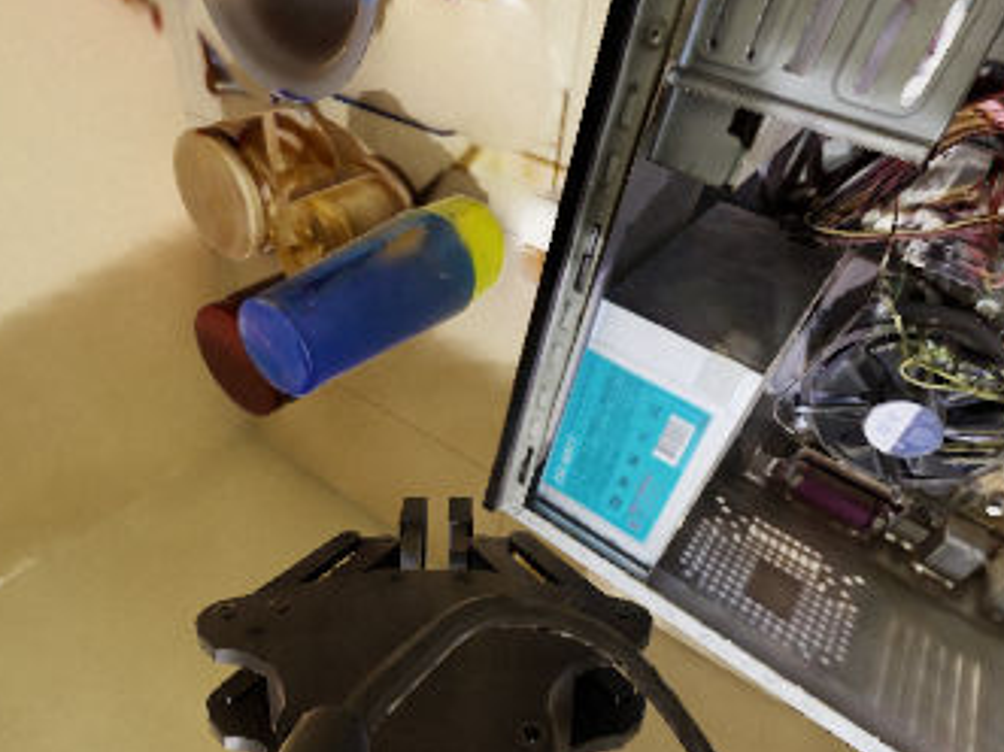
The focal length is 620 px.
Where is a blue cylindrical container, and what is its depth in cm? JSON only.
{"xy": [435, 253], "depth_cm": 42.2}
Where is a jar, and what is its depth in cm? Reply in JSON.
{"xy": [304, 150], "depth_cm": 52.5}
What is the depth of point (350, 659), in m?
0.11
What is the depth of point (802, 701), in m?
0.29
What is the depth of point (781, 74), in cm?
18.7
